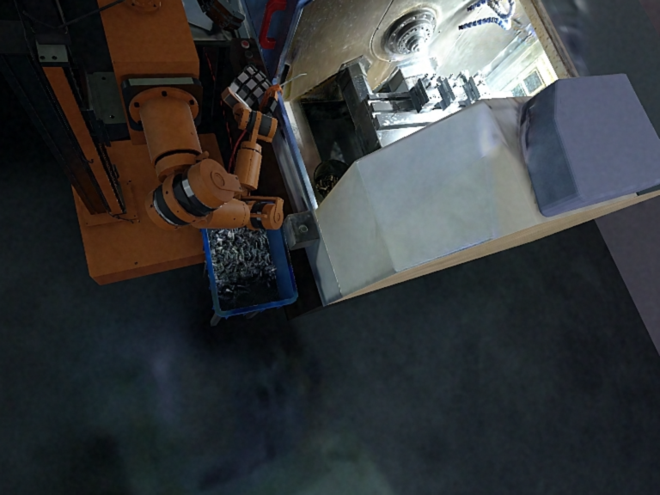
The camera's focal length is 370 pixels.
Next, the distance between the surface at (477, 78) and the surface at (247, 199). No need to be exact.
about 1.0 metres
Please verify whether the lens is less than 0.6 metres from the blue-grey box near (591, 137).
no
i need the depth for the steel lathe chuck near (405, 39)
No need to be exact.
about 1.4 metres
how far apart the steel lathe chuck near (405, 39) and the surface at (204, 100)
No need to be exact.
about 1.3 metres
